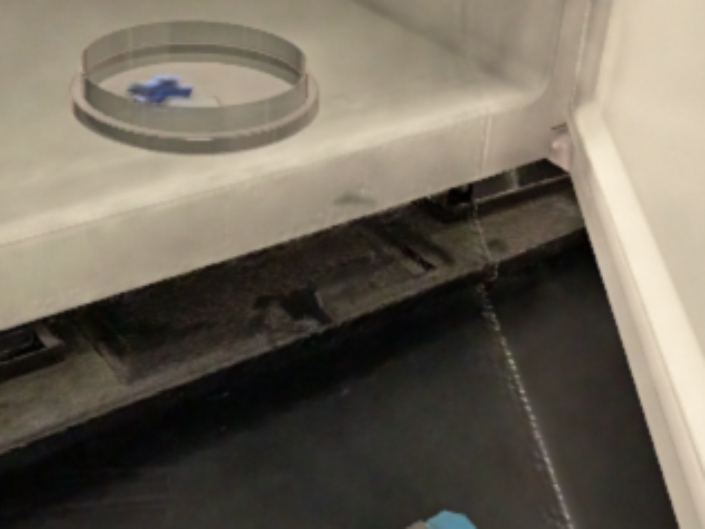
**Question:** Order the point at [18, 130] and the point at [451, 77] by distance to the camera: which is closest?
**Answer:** the point at [18, 130]

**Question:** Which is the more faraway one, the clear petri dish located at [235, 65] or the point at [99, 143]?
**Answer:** the clear petri dish located at [235, 65]

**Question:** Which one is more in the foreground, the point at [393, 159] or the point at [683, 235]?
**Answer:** the point at [683, 235]

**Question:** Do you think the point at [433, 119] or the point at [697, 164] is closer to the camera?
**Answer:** the point at [697, 164]

